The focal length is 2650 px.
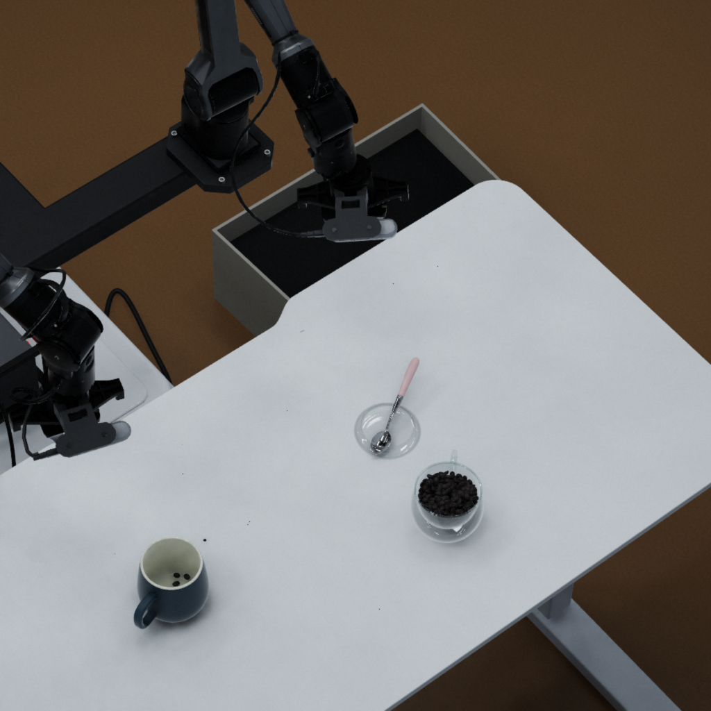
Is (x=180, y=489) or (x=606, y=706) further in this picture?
(x=606, y=706)

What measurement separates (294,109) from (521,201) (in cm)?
118.3

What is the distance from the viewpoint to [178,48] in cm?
506.5

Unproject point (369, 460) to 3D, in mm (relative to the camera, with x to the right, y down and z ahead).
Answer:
(18, 143, 3597)

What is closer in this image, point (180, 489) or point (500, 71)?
point (180, 489)

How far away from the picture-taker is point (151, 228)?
4800mm

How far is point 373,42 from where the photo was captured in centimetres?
508.5

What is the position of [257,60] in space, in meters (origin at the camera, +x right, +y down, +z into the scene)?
(-0.186, -0.564, 5.052)

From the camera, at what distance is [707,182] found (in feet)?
16.050

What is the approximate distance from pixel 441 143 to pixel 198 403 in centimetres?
123.9

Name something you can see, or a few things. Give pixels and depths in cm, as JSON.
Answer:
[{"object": "dark blue cup", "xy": [191, 600], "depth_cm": 339.7}, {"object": "clear glass coffee cup", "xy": [441, 528], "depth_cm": 346.9}, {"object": "pink-handled spoon", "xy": [385, 439], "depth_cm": 361.1}]

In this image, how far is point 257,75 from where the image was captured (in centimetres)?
356.1

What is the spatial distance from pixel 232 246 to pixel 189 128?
0.881 meters

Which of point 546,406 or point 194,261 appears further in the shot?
point 194,261

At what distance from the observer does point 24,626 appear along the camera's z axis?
11.255 feet

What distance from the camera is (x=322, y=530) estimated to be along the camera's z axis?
352.8 cm

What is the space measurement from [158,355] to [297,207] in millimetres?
356

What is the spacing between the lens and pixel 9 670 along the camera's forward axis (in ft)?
11.127
